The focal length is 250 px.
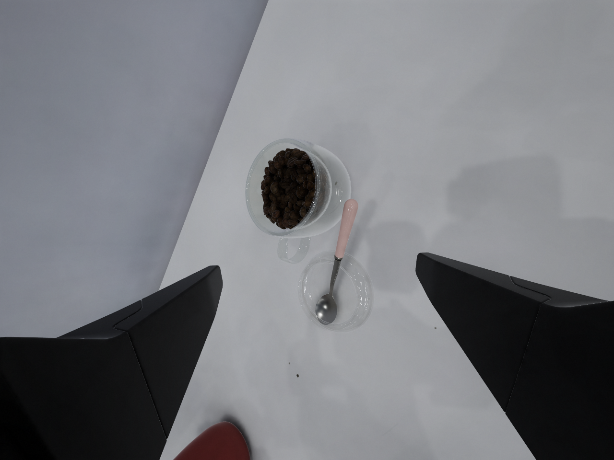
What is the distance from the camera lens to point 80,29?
0.835ft

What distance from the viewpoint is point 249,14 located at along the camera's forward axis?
0.347 metres

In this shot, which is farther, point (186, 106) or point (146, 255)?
point (146, 255)

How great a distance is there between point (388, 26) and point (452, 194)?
0.180 meters

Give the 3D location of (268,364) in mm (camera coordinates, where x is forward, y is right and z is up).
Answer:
(346, -53, -189)

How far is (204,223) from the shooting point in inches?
17.04

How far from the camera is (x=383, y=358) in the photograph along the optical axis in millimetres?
251

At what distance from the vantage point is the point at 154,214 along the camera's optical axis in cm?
43.7

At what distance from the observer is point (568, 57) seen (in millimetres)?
173

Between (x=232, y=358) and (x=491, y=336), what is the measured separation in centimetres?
40.1

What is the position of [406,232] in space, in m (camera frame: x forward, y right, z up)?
(0.237, 0.095, -0.003)

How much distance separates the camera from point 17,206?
1.004ft

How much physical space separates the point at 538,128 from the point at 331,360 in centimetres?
28.8

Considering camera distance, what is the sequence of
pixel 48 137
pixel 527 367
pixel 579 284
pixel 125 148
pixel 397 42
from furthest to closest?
pixel 125 148 → pixel 48 137 → pixel 397 42 → pixel 579 284 → pixel 527 367

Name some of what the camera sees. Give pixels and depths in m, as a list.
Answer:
- clear coffee cup (320, 219): 0.216 m
- spoon (328, 308): 0.284 m

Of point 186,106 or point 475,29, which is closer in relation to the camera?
point 475,29

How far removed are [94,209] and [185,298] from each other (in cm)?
40.4

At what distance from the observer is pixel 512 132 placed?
0.191m
